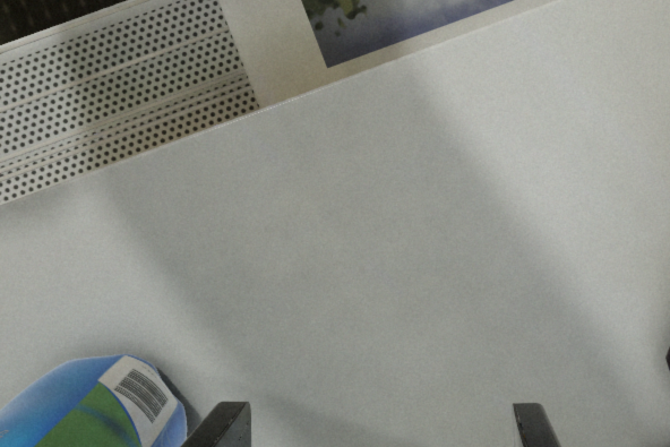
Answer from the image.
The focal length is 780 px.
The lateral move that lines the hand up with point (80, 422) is 5 inches left.
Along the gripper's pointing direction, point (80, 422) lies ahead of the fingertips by 4 inches.
